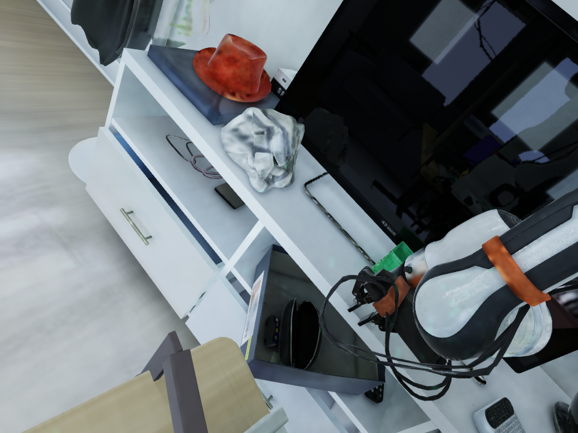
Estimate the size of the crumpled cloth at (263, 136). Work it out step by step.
Physical span ≈ 20.8 cm
Edges: (244, 111), (295, 178)
Apparent span = √((295 − 244)² + (178 − 111)²) = 84 px
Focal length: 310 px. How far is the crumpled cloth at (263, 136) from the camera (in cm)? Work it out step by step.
Depth = focal length × physical span / apparent span = 310 × 20.8 / 84 = 76.8 cm
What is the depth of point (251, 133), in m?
0.721
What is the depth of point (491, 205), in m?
0.709
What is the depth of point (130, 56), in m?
0.783
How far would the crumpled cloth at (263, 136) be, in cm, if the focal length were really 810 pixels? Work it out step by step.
Depth = focal length × physical span / apparent span = 810 × 20.8 / 84 = 200.6 cm
